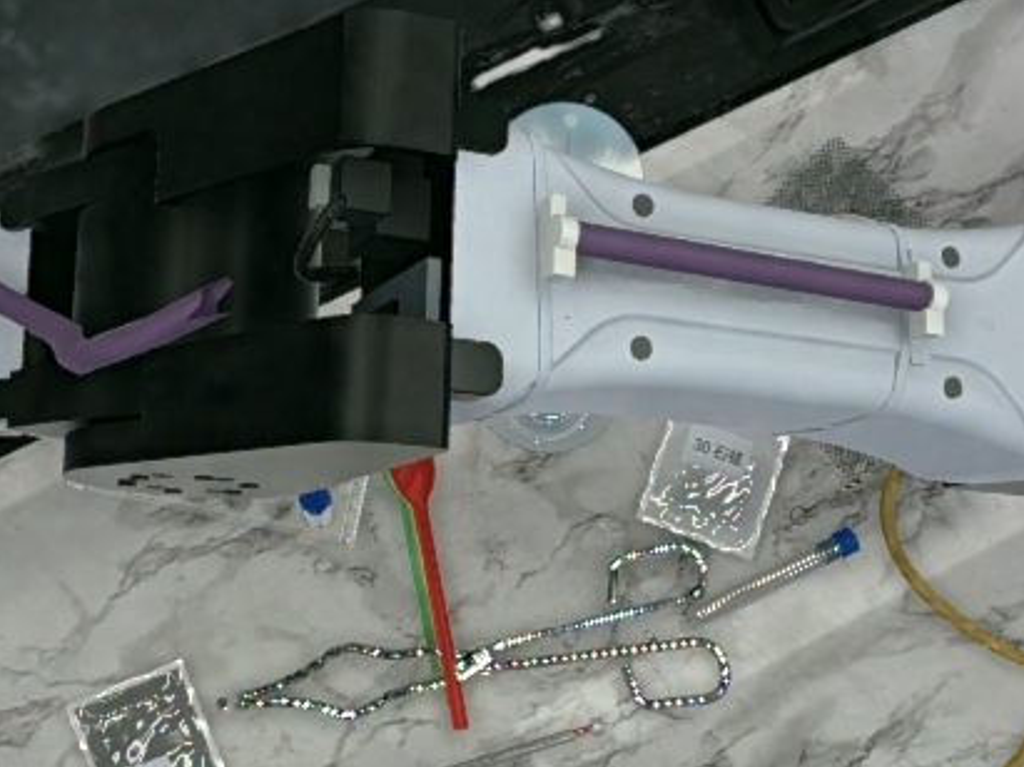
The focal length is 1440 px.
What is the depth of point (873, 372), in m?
0.33
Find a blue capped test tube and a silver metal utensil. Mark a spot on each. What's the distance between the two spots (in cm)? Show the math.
Blue capped test tube: at (716, 601), depth ≈ 65.9 cm
Silver metal utensil: at (487, 663), depth ≈ 65.6 cm
Offset in the image plane ≈ 10.9 cm
Depth offset = 65.9 − 65.6 = 0.3 cm
Straight-line distance = √(offset in the image plane² + depth offset²) = √(10.9² + 0.3²) = 10.9 cm
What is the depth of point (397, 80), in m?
0.29
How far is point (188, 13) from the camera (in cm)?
70.1
